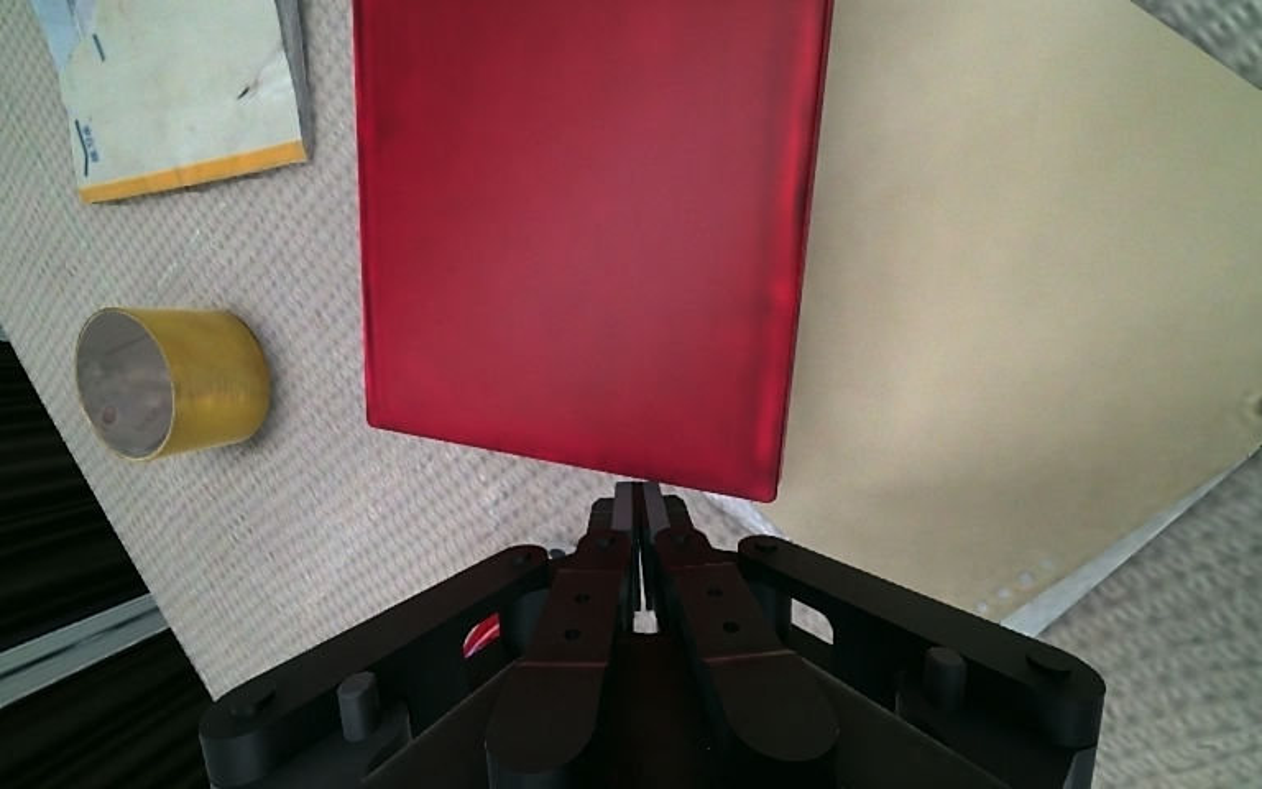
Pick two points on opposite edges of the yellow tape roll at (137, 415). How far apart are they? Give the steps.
Actual span: about 8.5 cm
Edge pixels: (172, 309), (172, 455)
Span in pixels = 455 - 309 = 146 px
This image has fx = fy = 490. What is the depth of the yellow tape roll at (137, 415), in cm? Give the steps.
Depth = focal length * actual span / span in pixels = 490 * 8.5 / 146 = 28.5 cm
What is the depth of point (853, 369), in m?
0.198
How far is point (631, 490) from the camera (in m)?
0.144
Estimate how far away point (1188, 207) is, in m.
0.162
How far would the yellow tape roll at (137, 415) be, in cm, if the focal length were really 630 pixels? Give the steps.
Depth = focal length * actual span / span in pixels = 630 * 8.5 / 146 = 36.7 cm
